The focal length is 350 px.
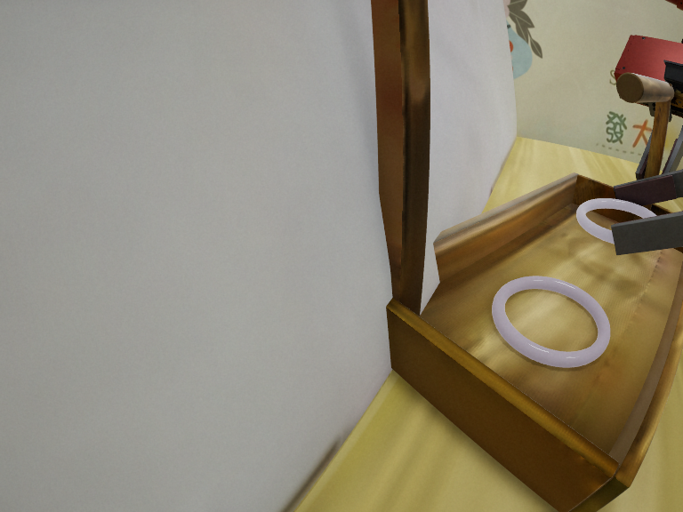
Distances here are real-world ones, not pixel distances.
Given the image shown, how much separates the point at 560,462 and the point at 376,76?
143mm

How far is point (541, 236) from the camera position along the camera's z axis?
0.25 meters

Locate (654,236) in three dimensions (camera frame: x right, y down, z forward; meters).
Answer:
(0.190, -0.012, 0.149)

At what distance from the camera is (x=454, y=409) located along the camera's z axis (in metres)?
0.12

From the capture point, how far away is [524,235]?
252 mm

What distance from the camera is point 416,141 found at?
114 mm

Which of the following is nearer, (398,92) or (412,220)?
(398,92)

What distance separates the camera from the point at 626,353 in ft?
0.45

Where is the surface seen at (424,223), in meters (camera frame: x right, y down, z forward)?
(0.033, -0.013, 0.134)

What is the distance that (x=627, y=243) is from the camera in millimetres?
165

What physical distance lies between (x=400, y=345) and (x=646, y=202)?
240mm

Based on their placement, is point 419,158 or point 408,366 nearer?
point 419,158

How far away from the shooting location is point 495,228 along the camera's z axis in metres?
0.22

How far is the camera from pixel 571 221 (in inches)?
10.61

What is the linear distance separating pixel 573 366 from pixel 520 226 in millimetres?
139

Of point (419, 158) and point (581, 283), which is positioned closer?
point (419, 158)

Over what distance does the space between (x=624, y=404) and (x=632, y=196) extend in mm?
182
